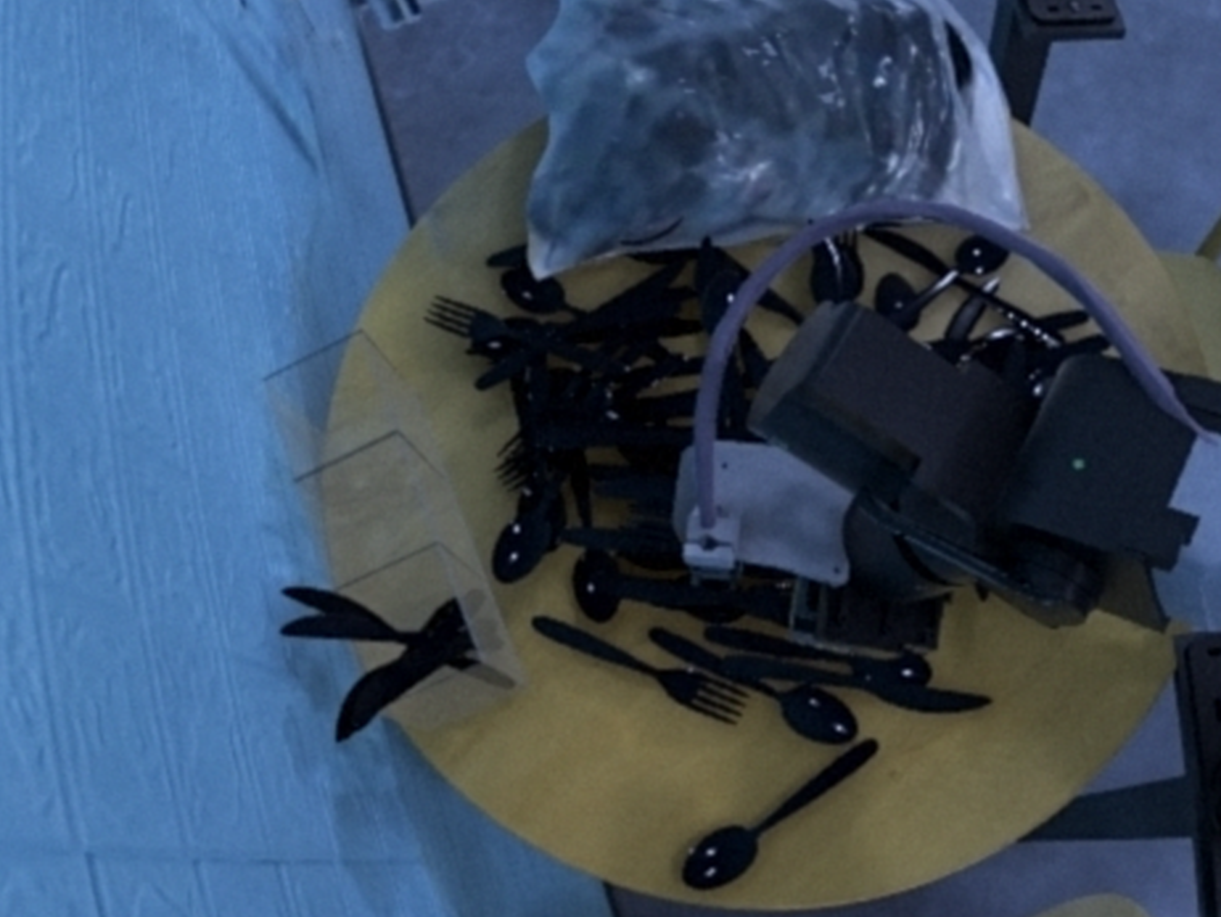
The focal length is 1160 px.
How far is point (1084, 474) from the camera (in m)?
0.336
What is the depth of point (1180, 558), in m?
0.311
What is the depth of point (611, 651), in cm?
69.7
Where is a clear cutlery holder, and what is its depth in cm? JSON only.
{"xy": [358, 440], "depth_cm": 76.8}
